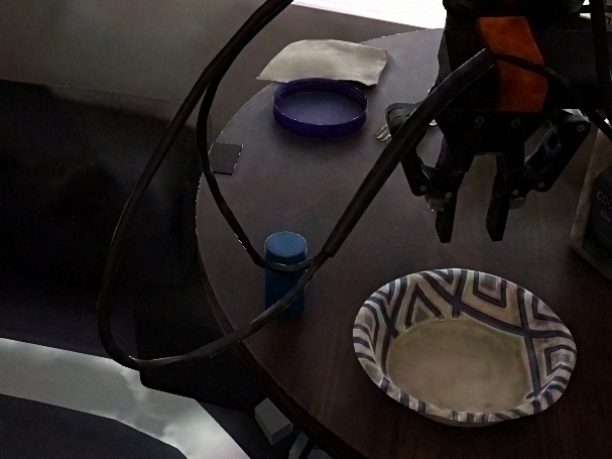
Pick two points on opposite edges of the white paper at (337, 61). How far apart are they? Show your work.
True size ≈ 12.2 cm
Edges: (272, 59), (384, 64)
Size in the image = √((384 − 272)² + (64 − 59)²) = 112 px
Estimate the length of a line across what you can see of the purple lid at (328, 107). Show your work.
True size ≈ 9.5 cm
Edges: (272, 107), (368, 107)
Size in the image = 368 − 272 = 96 px
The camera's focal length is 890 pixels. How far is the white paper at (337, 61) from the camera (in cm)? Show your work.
Distance from the camera = focal length × true size ÷ size in the image = 890 × 12.2 ÷ 112 = 96.9 cm
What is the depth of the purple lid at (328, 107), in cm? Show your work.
Distance from the camera = focal length × true size ÷ size in the image = 890 × 9.5 ÷ 96 = 88.1 cm
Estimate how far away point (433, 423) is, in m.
0.586
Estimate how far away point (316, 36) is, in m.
1.588
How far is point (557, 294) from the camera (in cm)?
69.9
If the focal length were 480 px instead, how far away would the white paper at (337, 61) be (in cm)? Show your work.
Distance from the camera = focal length × true size ÷ size in the image = 480 × 12.2 ÷ 112 = 52.3 cm
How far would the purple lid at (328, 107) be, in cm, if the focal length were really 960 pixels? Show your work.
Distance from the camera = focal length × true size ÷ size in the image = 960 × 9.5 ÷ 96 = 95.0 cm
